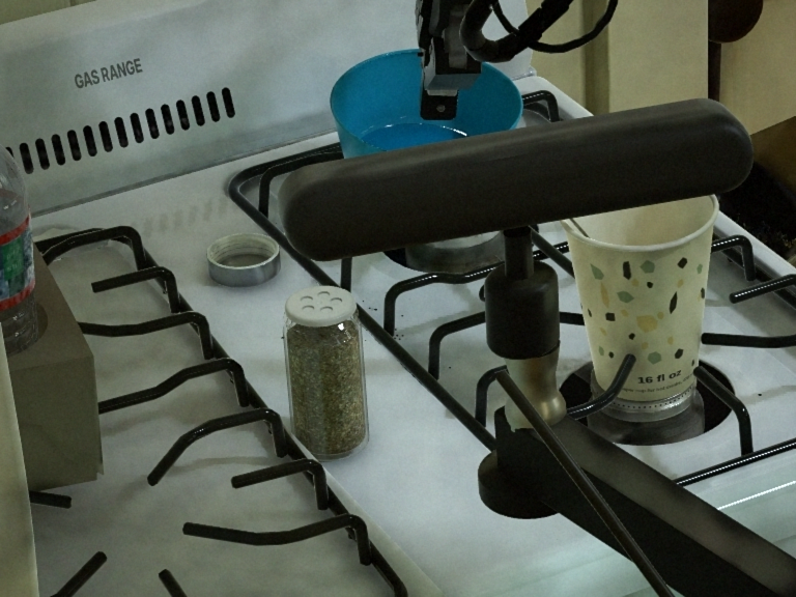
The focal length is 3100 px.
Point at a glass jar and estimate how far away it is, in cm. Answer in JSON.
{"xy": [315, 402], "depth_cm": 169.0}
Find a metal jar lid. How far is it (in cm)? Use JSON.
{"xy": [233, 253], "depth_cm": 191.7}
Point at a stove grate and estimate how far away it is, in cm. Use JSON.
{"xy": [466, 278], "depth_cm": 183.8}
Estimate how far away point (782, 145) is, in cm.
222.0
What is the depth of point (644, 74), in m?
2.270
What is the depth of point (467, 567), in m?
1.619
